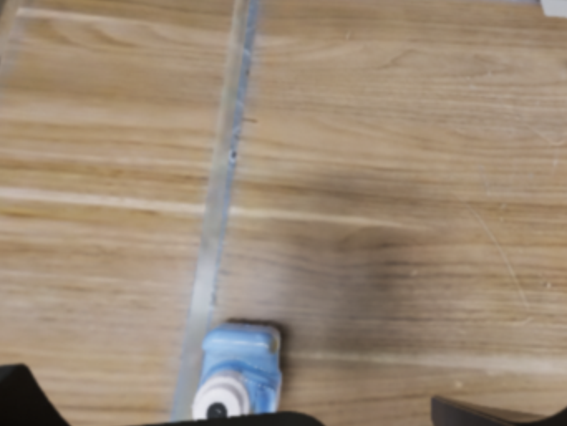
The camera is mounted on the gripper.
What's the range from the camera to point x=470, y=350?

Estimated at 25.0cm.

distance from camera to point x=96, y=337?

Estimated at 29.2cm.

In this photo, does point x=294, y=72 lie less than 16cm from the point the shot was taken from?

no

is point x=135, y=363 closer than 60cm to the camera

yes

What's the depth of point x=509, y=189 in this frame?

25.5cm or so.

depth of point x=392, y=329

26.0cm, roughly.

